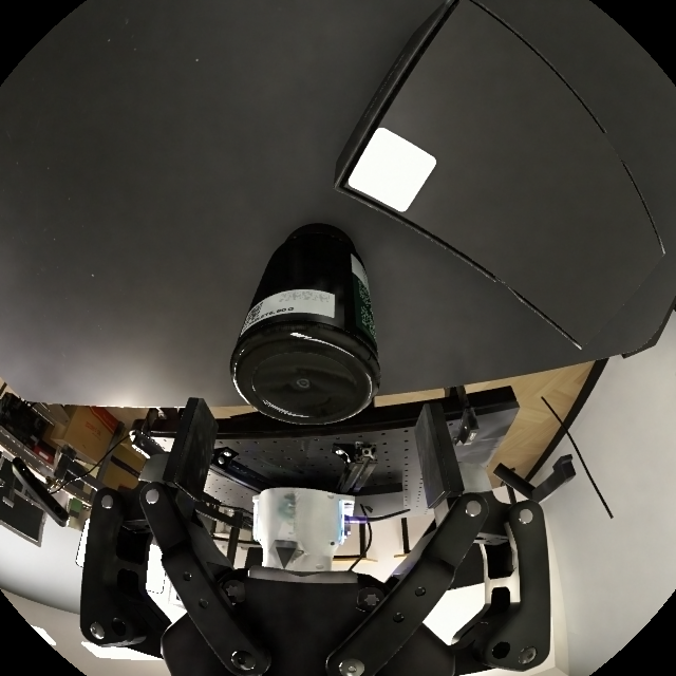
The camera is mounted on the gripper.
Prompt: Does the spot at (72,458) lie farther from the camera than the spot at (525,233)?
Options: No | Yes
Response: Yes

Prompt: Does the spot at (337,96) lie farther from the camera than the spot at (113,511)?
Options: No | Yes
Response: Yes

Prompt: Does the spot at (423,375) lie farther from the camera than the bottle at (288,376)?
Options: No | Yes
Response: Yes

Prompt: Does the spot at (350,321) lie farther from the camera than the spot at (512,473)?
Options: Yes | No
Response: No

Prompt: Let me check the distance from the spot at (113,511) to the bottle at (288,376).
Options: 6.1 centimetres | 8.6 centimetres
Response: 8.6 centimetres

Prompt: If you measured straight from the spot at (512,473) to the spot at (337,96) with a ruler, what would you get?
Options: 64.1 centimetres | 115.2 centimetres
Response: 64.1 centimetres

Prompt: How far is the spot at (525,233) from the spot at (72,458)?
Options: 25.5 centimetres | 54.1 centimetres | 37.2 centimetres | 78.8 centimetres
Response: 78.8 centimetres

